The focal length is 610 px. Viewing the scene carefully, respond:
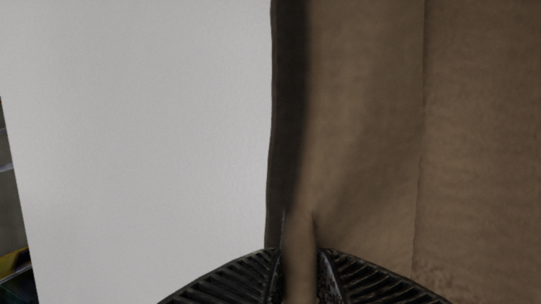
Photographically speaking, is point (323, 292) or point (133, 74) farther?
point (133, 74)

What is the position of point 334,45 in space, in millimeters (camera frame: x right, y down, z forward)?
(18, -29, 167)

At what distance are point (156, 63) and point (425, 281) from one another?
0.181 m

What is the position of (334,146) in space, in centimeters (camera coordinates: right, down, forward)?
(1.8, -0.2, 17.0)

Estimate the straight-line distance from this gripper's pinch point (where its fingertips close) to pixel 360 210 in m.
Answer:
0.024

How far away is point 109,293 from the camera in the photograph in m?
0.440

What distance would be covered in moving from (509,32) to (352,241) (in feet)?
0.282

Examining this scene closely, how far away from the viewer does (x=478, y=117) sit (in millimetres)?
215

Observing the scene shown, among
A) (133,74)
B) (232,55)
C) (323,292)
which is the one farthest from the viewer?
(133,74)

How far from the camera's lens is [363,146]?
0.172 metres

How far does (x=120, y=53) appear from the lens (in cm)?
35.2

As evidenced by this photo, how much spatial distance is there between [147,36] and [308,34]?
0.607 ft

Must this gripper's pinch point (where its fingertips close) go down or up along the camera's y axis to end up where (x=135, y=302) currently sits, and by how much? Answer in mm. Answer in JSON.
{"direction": "down", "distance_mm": 71}

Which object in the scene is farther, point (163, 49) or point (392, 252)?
point (163, 49)

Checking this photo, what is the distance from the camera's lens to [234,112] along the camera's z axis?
0.306 meters

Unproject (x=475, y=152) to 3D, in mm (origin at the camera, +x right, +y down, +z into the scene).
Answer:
(73, 0, 220)

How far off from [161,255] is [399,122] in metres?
0.243

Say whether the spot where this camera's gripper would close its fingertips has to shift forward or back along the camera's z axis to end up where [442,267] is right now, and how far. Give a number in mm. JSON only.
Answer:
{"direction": "forward", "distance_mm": 72}

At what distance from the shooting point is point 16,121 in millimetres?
456

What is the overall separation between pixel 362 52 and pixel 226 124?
0.497 feet

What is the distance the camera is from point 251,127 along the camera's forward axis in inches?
11.86

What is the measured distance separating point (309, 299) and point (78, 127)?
11.19 inches

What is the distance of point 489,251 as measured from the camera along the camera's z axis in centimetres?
22.7

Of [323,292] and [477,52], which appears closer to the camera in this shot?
[323,292]

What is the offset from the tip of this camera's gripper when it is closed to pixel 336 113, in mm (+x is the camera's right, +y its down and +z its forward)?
(10, -43, 0)

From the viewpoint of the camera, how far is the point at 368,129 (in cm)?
17.3

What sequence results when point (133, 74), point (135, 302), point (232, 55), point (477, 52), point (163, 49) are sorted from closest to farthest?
point (477, 52)
point (232, 55)
point (163, 49)
point (133, 74)
point (135, 302)
